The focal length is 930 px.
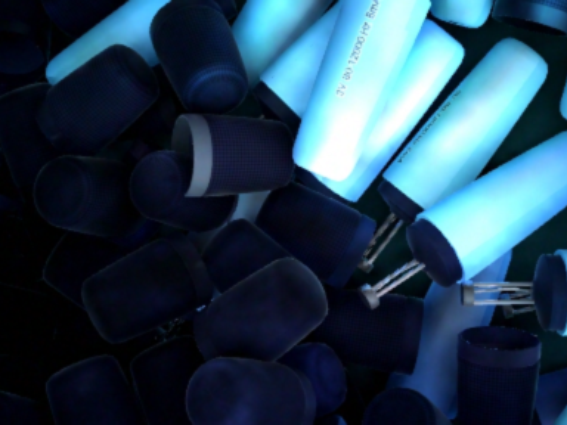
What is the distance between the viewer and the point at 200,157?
38.9 cm

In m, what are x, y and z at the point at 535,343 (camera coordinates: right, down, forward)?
(0.111, 0.058, 0.406)

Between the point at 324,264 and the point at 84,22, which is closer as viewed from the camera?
the point at 324,264

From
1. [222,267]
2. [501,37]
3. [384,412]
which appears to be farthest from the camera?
[501,37]

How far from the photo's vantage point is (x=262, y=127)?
0.41 metres

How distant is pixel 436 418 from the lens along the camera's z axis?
0.37 metres

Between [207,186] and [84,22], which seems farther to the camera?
[84,22]

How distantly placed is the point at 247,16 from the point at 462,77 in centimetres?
10.7

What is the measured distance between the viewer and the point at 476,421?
0.40m

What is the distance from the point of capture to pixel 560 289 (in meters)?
0.37

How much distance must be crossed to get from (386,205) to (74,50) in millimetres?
166

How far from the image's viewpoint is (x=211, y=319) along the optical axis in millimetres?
380

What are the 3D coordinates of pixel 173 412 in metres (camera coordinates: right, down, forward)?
(-0.046, 0.083, 0.385)

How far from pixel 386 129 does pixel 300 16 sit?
0.07 meters

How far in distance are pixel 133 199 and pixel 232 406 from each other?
0.11 meters

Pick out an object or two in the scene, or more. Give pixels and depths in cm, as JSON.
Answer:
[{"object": "dark cap", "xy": [93, 114], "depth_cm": 41.0}]

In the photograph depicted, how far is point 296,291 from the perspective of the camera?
0.37 m

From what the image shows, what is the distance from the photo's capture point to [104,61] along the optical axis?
407mm
